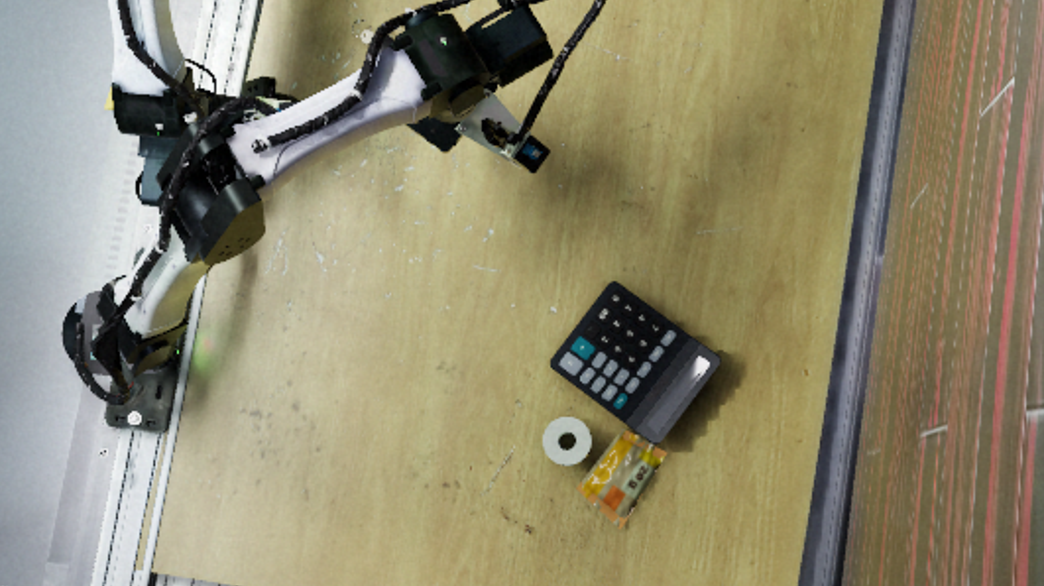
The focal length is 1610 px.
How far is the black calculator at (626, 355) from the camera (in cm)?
178.8
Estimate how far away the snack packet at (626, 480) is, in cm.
175.4
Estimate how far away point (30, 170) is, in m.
1.825
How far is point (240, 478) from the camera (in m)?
1.774
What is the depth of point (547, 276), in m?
1.786
